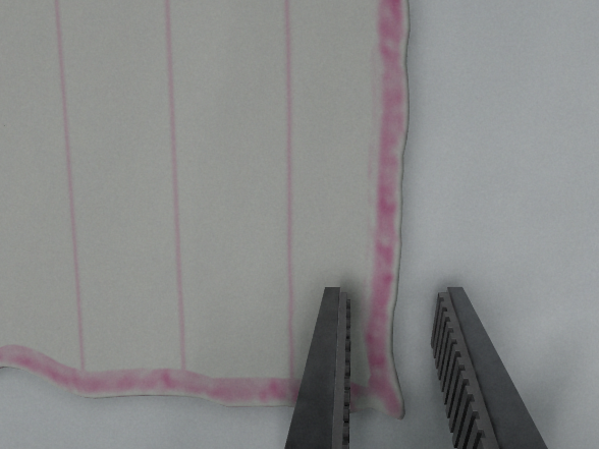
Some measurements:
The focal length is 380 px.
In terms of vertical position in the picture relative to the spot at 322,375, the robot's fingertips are further up.
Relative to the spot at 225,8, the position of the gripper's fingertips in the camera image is lower.
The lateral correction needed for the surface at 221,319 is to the left.
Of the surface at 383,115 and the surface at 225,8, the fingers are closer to the surface at 383,115.
